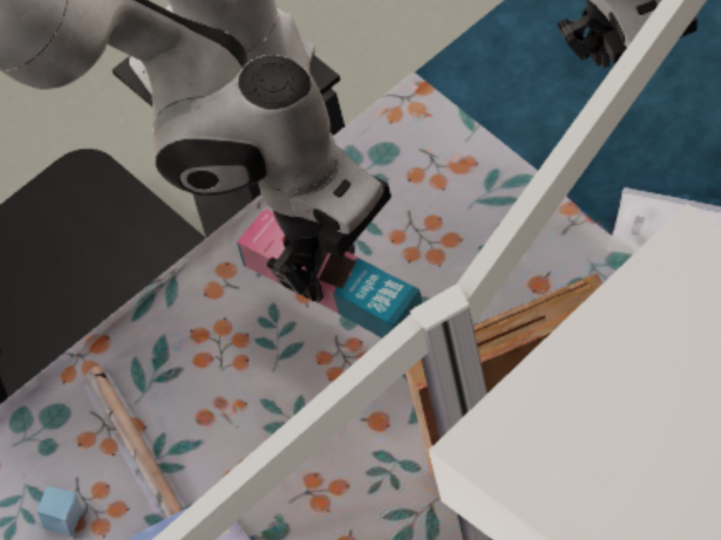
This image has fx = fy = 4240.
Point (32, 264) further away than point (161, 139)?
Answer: yep
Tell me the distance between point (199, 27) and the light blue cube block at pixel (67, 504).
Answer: That's roughly 1.7ft.
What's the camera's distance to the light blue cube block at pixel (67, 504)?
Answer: It's 14.6ft away.
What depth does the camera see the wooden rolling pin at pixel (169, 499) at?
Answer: It's roughly 14.6ft from the lens.
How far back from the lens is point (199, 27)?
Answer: About 14.2ft from the camera.
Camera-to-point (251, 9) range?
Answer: Approximately 15.0ft.
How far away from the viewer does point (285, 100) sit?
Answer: Somewhere near 13.8ft.
